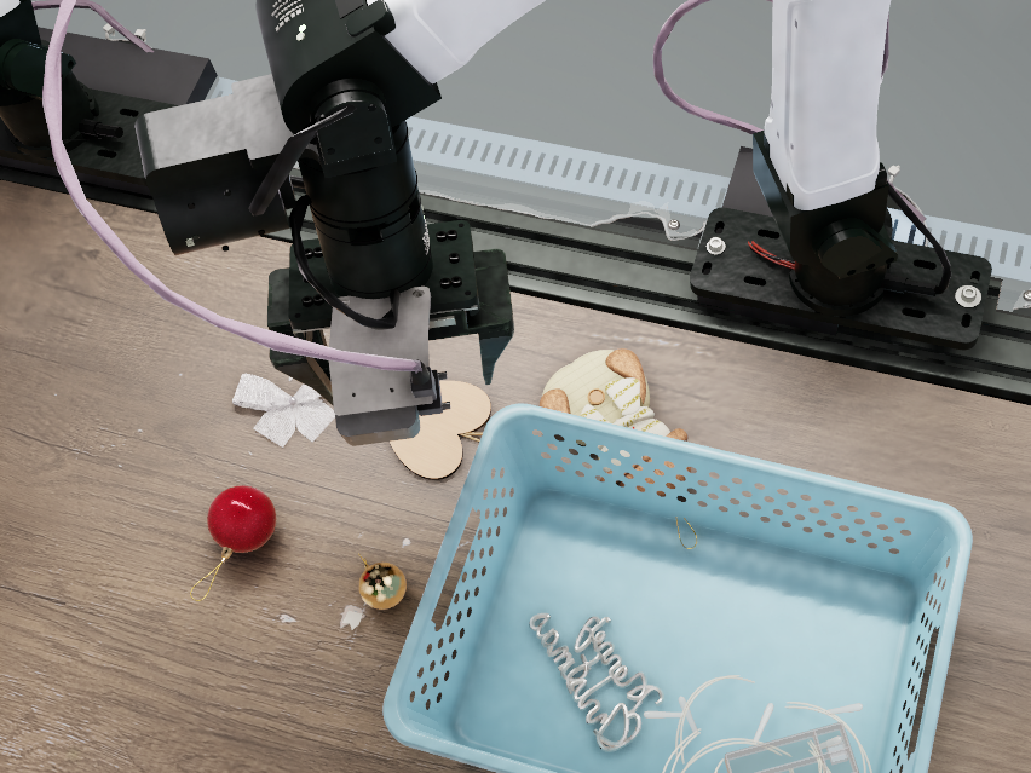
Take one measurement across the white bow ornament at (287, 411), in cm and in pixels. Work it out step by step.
Physical size ≈ 7.0 cm
Edge pixels: (239, 381), (320, 433)
Apparent size = √((320 − 239)² + (433 − 381)²) = 96 px
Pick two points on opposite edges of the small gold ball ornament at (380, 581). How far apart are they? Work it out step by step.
Physical size ≈ 3.0 cm
Edge pixels: (359, 582), (406, 580)
Apparent size = √((406 − 359)² + (582 − 580)²) = 47 px
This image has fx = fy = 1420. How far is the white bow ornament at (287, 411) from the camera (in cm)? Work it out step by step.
Depth = focal length × physical size ÷ apparent size = 1420 × 7.0 ÷ 96 = 103.5 cm
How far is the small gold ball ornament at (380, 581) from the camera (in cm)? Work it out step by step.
Depth = focal length × physical size ÷ apparent size = 1420 × 3.0 ÷ 47 = 90.6 cm
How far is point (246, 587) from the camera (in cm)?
93.8
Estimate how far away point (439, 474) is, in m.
0.962
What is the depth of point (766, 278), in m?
0.983
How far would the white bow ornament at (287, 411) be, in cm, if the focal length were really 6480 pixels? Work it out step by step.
Depth = focal length × physical size ÷ apparent size = 6480 × 7.0 ÷ 96 = 472.5 cm
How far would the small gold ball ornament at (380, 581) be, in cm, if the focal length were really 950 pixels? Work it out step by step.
Depth = focal length × physical size ÷ apparent size = 950 × 3.0 ÷ 47 = 60.6 cm
